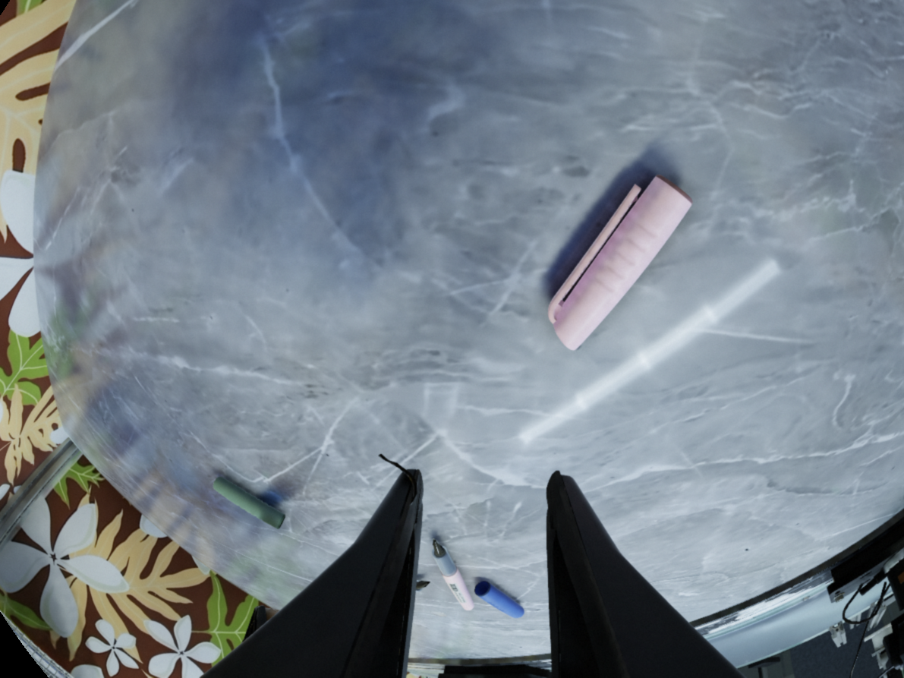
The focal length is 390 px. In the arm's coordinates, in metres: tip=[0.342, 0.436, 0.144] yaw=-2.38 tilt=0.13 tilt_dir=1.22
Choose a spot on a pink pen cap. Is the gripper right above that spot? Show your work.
Pink pen cap: at (620, 275)
Where the gripper would land: (504, 378)
Error right in the image ≈ 0.032 m
Error up in the image ≈ 0.051 m
Image right, in the arm's axes = (cos(yaw), sin(yaw)) = (cos(-2.38), sin(-2.38)) = (-0.724, -0.690)
Image up, in the arm's axes = (-sin(yaw), cos(yaw)) = (0.690, -0.724)
Move = error right × image right + error up × image up = 0.032 × (-0.724, -0.690) + 0.051 × (0.690, -0.724) = (0.012, -0.059) m
New position = tip + move = (0.342, 0.436) + (0.012, -0.059) = (0.354, 0.377) m
Distance to move = √(0.012² + (-0.059)²) = 0.060 m
Lined up (within 0.02 m)? 0.060 ≥ 0.02, so no
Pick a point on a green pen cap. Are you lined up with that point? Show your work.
Green pen cap: at (264, 514)
Where the gripper would land: (504, 378)
Error right in the image ≈ -0.164 m
Error up in the image ≈ -0.149 m
Image right, in the arm's axes = (cos(yaw), sin(yaw)) = (cos(-2.38), sin(-2.38)) = (-0.724, -0.690)
Image up, in the arm's axes = (-sin(yaw), cos(yaw)) = (0.690, -0.724)
Move = error right × image right + error up × image up = -0.164 × (-0.724, -0.690) + (-0.149) × (0.690, -0.724) = (0.016, 0.221) m
New position = tip + move = (0.342, 0.436) + (0.016, 0.221) = (0.358, 0.657) m
Distance to move = √(0.016² + 0.221²) = 0.222 m
Lined up (within 0.02 m)? 0.222 ≥ 0.02, so no
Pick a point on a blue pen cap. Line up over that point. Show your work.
Blue pen cap: at (516, 610)
Where the gripper would land: (504, 378)
Error right in the image ≈ 0.027 m
Error up in the image ≈ -0.231 m
Image right, in the arm's axes = (cos(yaw), sin(yaw)) = (cos(-2.38), sin(-2.38)) = (-0.724, -0.690)
Image up, in the arm's axes = (-sin(yaw), cos(yaw)) = (0.690, -0.724)
Move = error right × image right + error up × image up = 0.027 × (-0.724, -0.690) + (-0.231) × (0.690, -0.724) = (-0.179, 0.149) m
New position = tip + move = (0.342, 0.436) + (-0.179, 0.149) = (0.163, 0.585) m
Distance to move = √((-0.179)² + 0.149²) = 0.233 m
Lined up to begin with (within 0.02 m)? 0.233 ≥ 0.02, so no
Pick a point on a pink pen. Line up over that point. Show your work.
Pink pen: at (465, 601)
Where the gripper would land: (504, 378)
Error right in the image ≈ -0.014 m
Error up in the image ≈ -0.224 m
Image right, in the arm's axes = (cos(yaw), sin(yaw)) = (cos(-2.38), sin(-2.38)) = (-0.724, -0.690)
Image up, in the arm's axes = (-sin(yaw), cos(yaw)) = (0.690, -0.724)
Move = error right × image right + error up × image up = -0.014 × (-0.724, -0.690) + (-0.224) × (0.690, -0.724) = (-0.144, 0.172) m
New position = tip + move = (0.342, 0.436) + (-0.144, 0.172) = (0.198, 0.608) m
Distance to move = √((-0.144)² + 0.172²) = 0.224 m
Lined up to begin with (within 0.02 m)? 0.224 ≥ 0.02, so no
